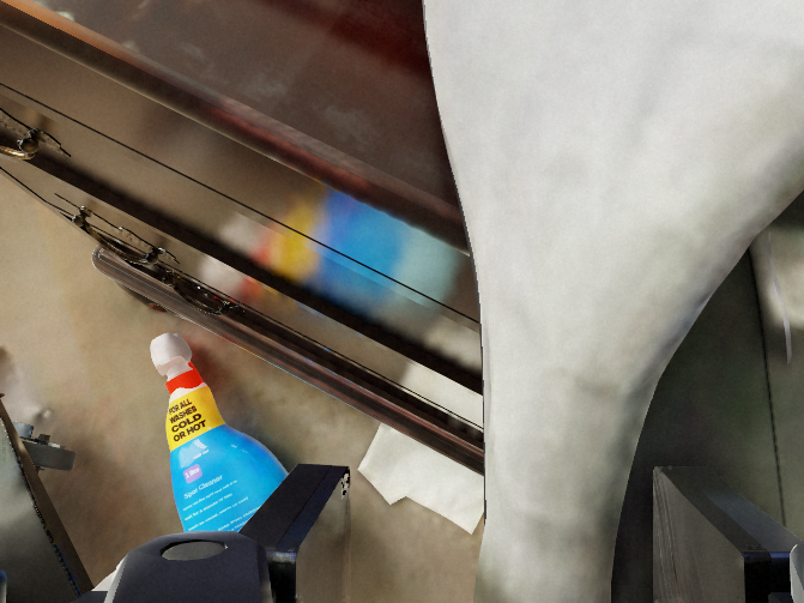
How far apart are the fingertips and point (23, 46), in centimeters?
22.0 cm
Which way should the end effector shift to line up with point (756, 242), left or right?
Right
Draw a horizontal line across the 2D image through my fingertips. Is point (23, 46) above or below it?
Above
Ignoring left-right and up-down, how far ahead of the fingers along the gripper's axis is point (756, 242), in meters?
0.019 m
